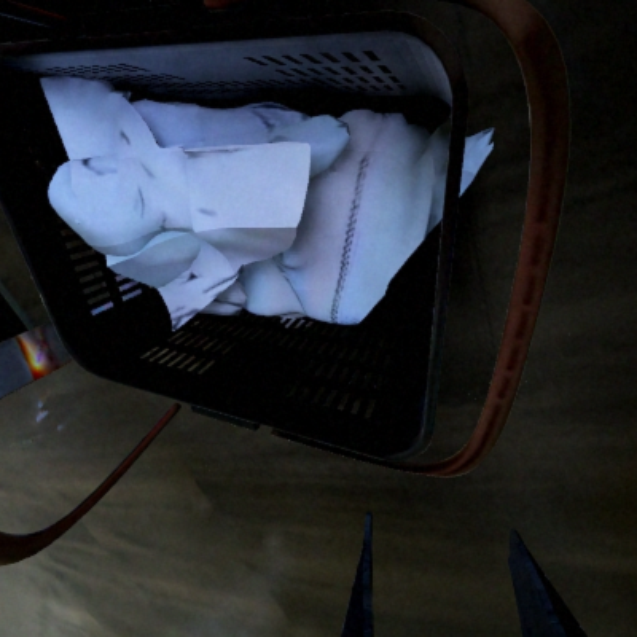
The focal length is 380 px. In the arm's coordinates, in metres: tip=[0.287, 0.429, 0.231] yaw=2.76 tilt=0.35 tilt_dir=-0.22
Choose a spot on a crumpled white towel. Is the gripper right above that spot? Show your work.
Crumpled white towel: at (211, 196)
Where the gripper would land: (503, 228)
Offset right in the picture ≈ -0.209 m
Offset up in the picture ≈ 0.035 m
Picture right, in the arm's axes = (cos(yaw), sin(yaw)) = (cos(2.76), sin(2.76)) = (-0.928, 0.372)
Picture up, in the arm's axes = (-sin(yaw), cos(yaw)) = (-0.372, -0.928)
Move = offset right * picture right + offset up * picture up = -0.209 * (-0.928, 0.372) + 0.035 * (-0.372, -0.928) = (0.181, -0.110) m
Target = tip + move = (0.287, 0.429) + (0.181, -0.110) = (0.468, 0.319) m
Distance to move = sqrt(0.181^2 + (-0.110)^2) = 0.212 m
Lined up (within 0.02 m)? 0.212 >= 0.02, so no
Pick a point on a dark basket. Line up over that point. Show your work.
Dark basket: at (137, 42)
Where the gripper would land: (503, 228)
Offset right in the picture ≈ -0.189 m
Offset up in the picture ≈ 0.121 m
Picture right, in the arm's axes = (cos(yaw), sin(yaw)) = (cos(2.76), sin(2.76)) = (-0.928, 0.372)
Picture up, in the arm's axes = (-sin(yaw), cos(yaw)) = (-0.372, -0.928)
Move = offset right * picture right + offset up * picture up = -0.189 * (-0.928, 0.372) + 0.121 * (-0.372, -0.928) = (0.130, -0.183) m
Target = tip + move = (0.287, 0.429) + (0.130, -0.183) = (0.417, 0.246) m
Distance to move = sqrt(0.130^2 + (-0.183)^2) = 0.224 m
Lined up already (within 0.02 m)? 0.224 >= 0.02, so no
